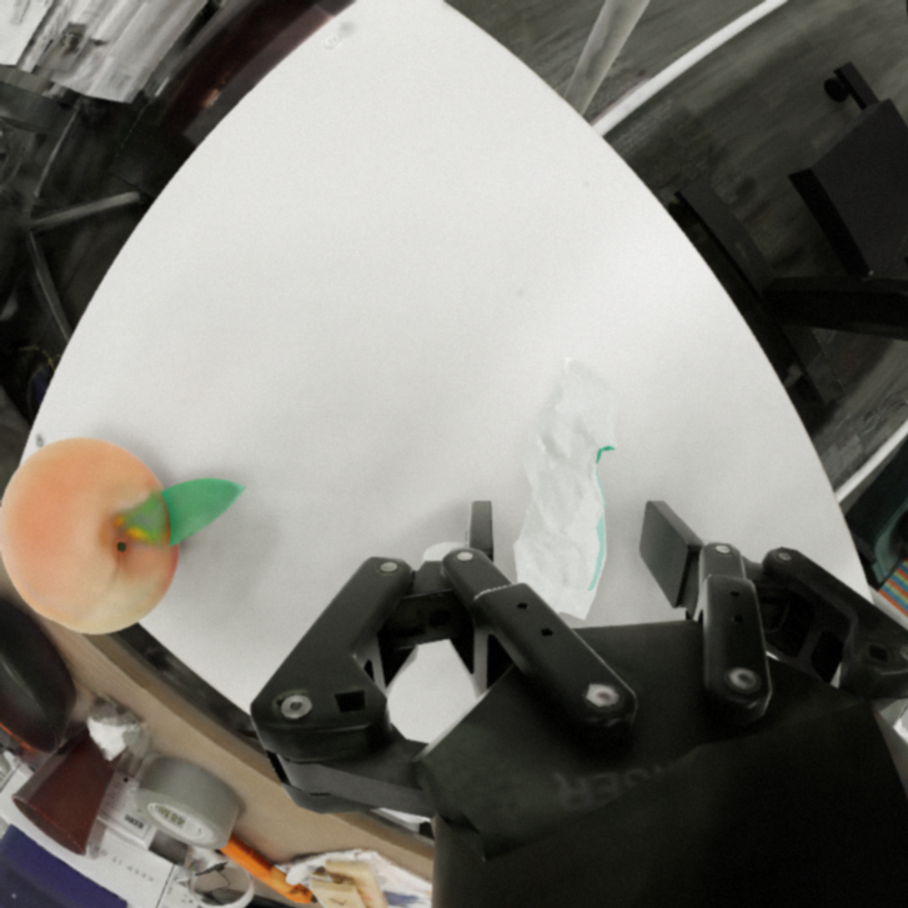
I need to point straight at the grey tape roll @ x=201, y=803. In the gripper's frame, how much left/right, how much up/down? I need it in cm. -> Move the gripper 29.2 centimeters left and 32.3 centimeters down.
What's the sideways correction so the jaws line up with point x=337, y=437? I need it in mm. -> Probably 82 millimeters left.
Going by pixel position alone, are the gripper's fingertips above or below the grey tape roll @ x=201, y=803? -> In the image, the gripper's fingertips are above the grey tape roll @ x=201, y=803.
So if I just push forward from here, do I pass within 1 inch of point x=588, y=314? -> no
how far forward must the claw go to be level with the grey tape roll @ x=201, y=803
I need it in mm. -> It's 42 millimeters.
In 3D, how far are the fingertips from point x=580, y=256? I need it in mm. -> 92 millimeters, roughly.
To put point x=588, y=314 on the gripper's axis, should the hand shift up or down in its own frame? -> In the end effector's frame, pointing straight at point x=588, y=314 requires the gripper to move up.
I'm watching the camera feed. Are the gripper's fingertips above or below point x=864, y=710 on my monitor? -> In the image, the gripper's fingertips are above point x=864, y=710.
